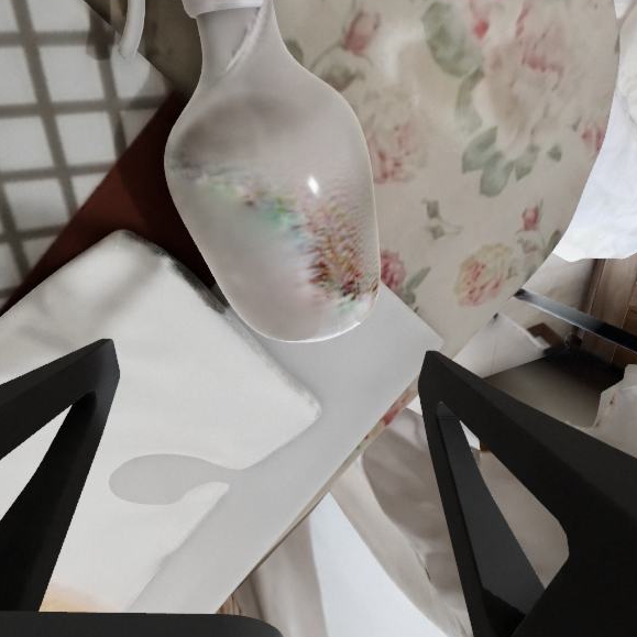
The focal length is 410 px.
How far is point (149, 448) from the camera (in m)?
0.257
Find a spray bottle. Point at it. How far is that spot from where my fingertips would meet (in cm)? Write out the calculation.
Where the fingertips would meet: pixel (271, 361), depth ~ 11.9 cm
Spray bottle: pixel (250, 177), depth ~ 14.9 cm
Ahead = object depth - fingertip depth = 14.9 - 11.9 = 3.0 cm
Right of the fingertips ~ -1.0 cm
Down from the fingertips ~ -6.1 cm
Distance = sqrt(ahead**2 + right**2 + down**2) = sqrt(3.0**2 + (-1.0)**2 + (-6.1)**2) = 6.9 cm
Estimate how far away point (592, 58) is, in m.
0.291
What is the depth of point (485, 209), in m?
0.304
